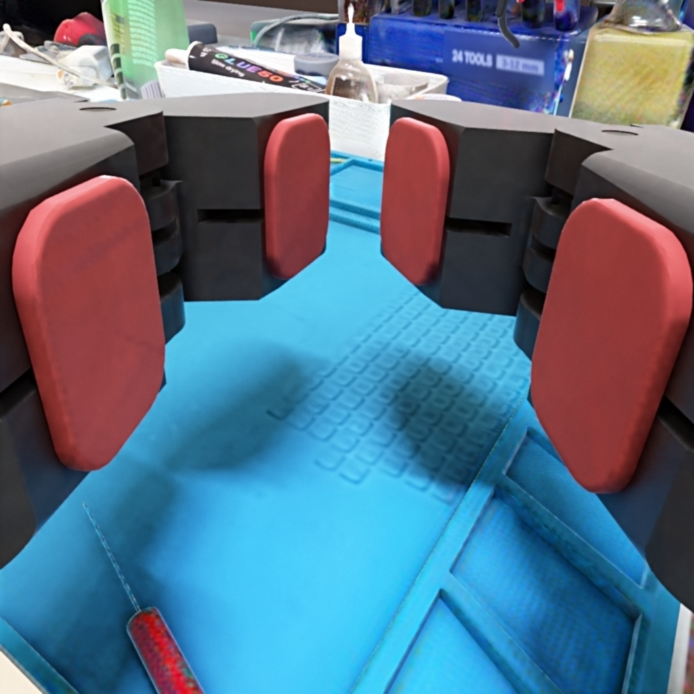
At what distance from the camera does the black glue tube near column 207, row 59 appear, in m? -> Somewhere near 0.420m.
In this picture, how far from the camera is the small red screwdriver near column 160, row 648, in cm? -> Maybe 11.6cm.
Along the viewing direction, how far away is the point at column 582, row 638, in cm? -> About 12.8cm.
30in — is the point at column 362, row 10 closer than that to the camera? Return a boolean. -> true
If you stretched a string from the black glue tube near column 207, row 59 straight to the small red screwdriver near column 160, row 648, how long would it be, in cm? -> Best guess: 41.3cm.
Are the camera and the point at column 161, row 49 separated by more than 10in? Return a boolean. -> true
